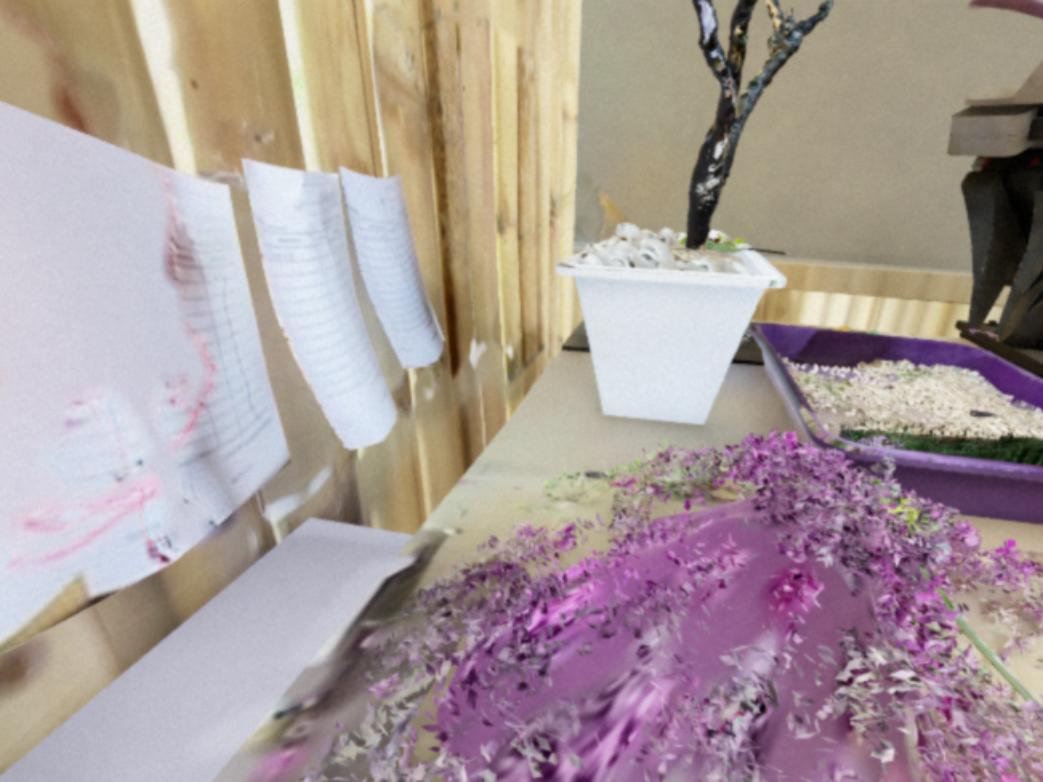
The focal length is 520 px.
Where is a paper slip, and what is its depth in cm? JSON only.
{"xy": [378, 252], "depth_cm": 34.6}
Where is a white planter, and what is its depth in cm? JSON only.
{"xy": [641, 314], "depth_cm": 36.2}
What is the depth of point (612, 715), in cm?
15.3
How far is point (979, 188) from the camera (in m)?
0.361
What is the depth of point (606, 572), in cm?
20.7
